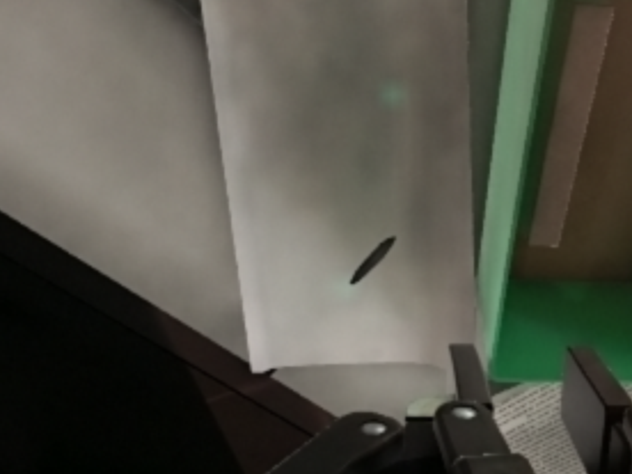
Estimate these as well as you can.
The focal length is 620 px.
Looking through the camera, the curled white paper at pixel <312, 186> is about 24.5 cm away.
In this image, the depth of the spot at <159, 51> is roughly 24.3 cm.
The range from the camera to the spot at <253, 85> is 22.9 cm.
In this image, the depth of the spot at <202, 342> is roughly 25.8 cm.
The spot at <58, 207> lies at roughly 28.7 cm from the camera.
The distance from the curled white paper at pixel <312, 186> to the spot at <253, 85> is 4.2 cm.
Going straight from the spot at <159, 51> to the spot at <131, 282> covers 11.2 cm.
